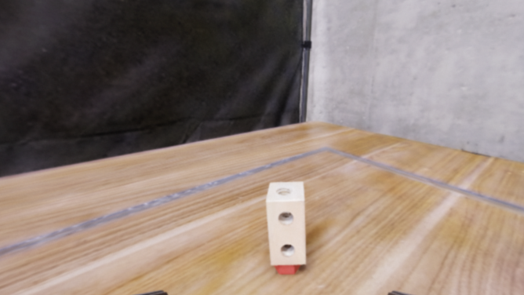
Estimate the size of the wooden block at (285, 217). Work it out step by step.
Physical size ≈ 6.7 cm
Edge pixels: (284, 182), (287, 265)
Size in pixels = √((287 − 284)² + (265 − 182)²) = 83 px
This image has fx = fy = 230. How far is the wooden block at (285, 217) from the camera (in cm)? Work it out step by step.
Depth = focal length × physical size ÷ size in pixels = 230 × 6.7 ÷ 83 = 18.6 cm
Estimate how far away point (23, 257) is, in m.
0.214
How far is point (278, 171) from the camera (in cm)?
40.5
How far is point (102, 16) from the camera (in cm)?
44.0
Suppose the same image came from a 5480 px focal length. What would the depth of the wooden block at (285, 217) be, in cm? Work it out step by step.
Depth = focal length × physical size ÷ size in pixels = 5480 × 6.7 ÷ 83 = 442.4 cm
